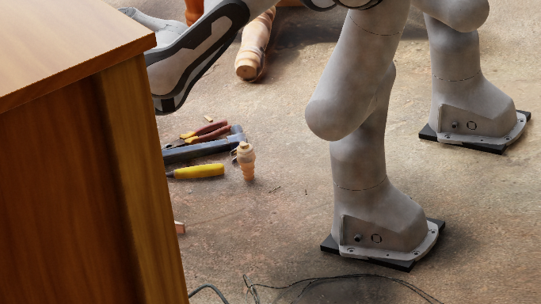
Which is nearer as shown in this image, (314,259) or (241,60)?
(314,259)

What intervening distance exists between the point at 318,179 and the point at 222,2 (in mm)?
741

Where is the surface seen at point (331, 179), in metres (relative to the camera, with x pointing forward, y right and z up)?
(3.309, 0.135, -0.060)

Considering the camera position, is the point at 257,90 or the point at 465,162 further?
the point at 257,90

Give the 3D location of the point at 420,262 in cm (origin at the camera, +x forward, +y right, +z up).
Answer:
(301.2, 30.3, -22.3)

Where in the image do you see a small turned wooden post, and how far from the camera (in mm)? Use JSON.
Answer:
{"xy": [245, 161], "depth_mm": 3296}

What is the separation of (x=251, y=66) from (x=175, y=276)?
1590 millimetres

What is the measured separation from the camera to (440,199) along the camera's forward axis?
3197mm

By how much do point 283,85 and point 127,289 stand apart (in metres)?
1.604

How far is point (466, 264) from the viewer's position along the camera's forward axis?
2.987 meters

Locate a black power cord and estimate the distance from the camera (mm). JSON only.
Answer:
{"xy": [210, 285], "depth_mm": 2768}

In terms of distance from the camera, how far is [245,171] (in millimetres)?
3317

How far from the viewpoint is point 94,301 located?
6.919 ft

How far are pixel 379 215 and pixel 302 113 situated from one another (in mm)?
615

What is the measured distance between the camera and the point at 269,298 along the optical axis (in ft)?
9.738

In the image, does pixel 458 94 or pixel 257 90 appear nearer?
pixel 458 94

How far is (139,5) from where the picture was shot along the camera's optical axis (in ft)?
13.607

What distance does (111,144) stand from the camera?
6.553ft

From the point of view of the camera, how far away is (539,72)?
141.47 inches
